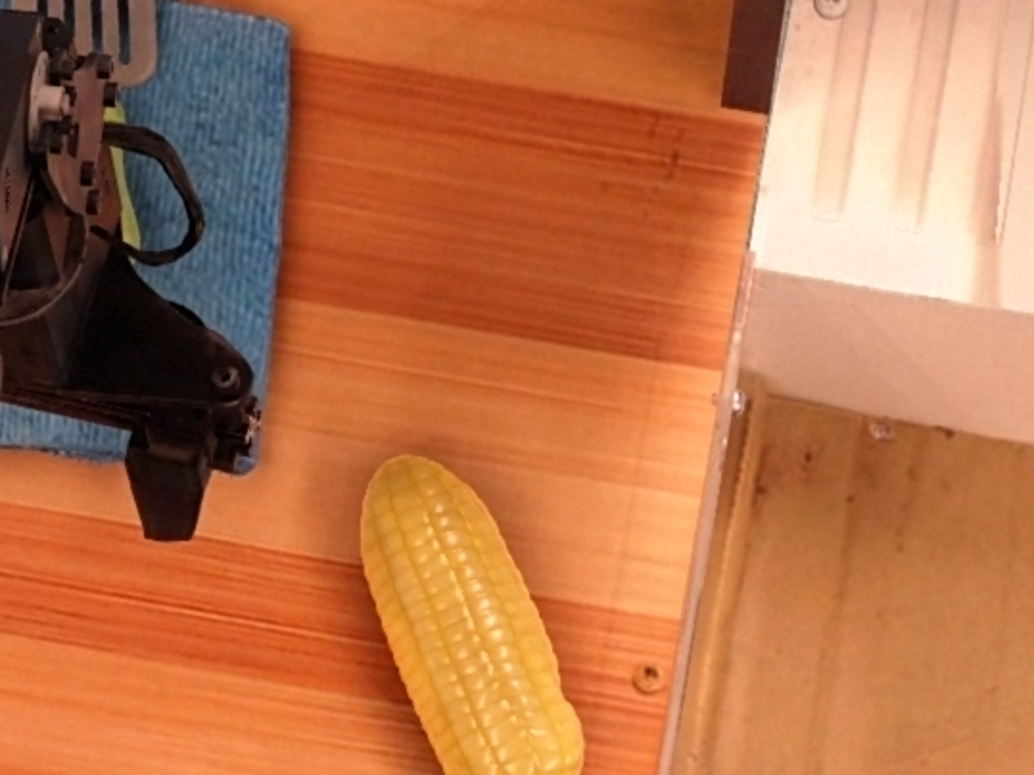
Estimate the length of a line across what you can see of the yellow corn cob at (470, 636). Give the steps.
Physical span ≈ 3.4 cm
Edges: (397, 667), (536, 610)
Span in pixels = sqrt((536 - 397)^2 + (667 - 610)^2) = 150 px
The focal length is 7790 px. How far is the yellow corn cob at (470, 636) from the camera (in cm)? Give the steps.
Distance = focal length * physical span / span in pixels = 7790 * 3.4 / 150 = 176.6 cm
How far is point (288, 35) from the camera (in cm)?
180.0
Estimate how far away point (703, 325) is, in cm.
179.2
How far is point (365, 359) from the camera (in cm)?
178.4
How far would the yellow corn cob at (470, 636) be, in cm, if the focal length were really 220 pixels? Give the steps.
Distance = focal length * physical span / span in pixels = 220 * 3.4 / 150 = 5.0 cm
